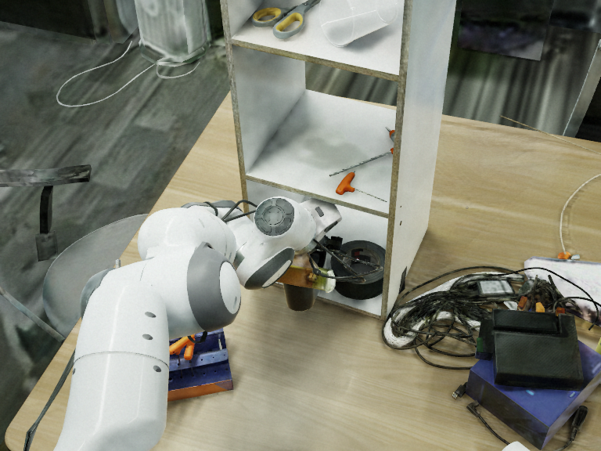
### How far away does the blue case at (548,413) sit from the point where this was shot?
Approx. 1.39 m.

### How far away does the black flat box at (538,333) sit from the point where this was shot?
Approx. 1.48 m.

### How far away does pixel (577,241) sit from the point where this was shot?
Approx. 1.78 m.

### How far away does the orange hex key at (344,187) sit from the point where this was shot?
Approx. 1.46 m.

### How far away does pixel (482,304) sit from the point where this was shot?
Approx. 1.66 m.

